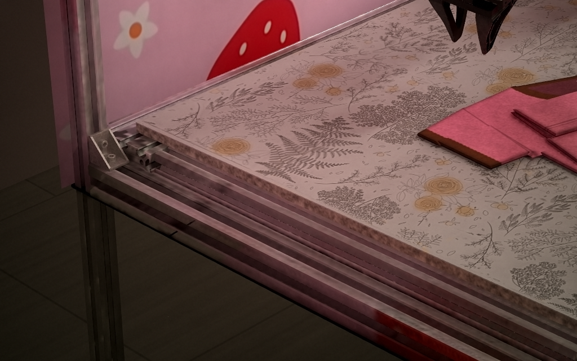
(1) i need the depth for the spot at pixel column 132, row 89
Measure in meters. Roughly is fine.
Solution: 2.0 meters
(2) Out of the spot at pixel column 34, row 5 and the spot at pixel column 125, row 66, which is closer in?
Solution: the spot at pixel column 125, row 66
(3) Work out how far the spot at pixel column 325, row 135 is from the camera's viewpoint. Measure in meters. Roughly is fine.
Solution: 1.9 meters
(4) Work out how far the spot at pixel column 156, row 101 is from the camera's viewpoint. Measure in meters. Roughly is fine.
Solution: 2.0 meters
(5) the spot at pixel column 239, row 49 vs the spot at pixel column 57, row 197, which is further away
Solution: the spot at pixel column 57, row 197
